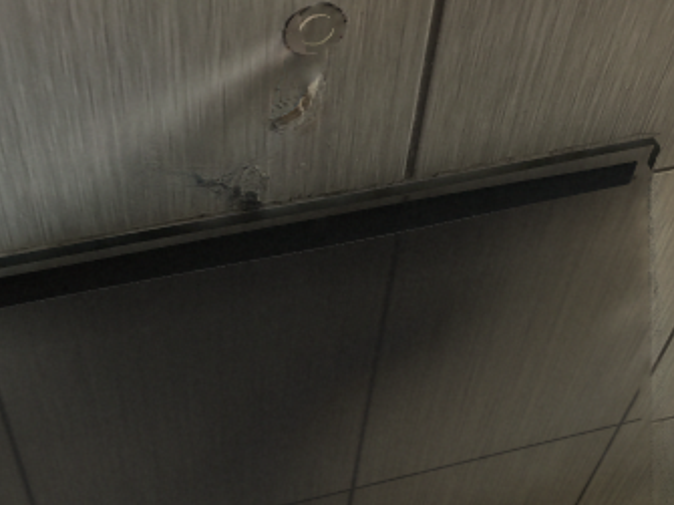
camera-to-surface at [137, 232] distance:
76.7 centimeters
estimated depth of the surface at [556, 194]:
88.0 centimeters
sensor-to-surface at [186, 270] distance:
81.3 centimeters
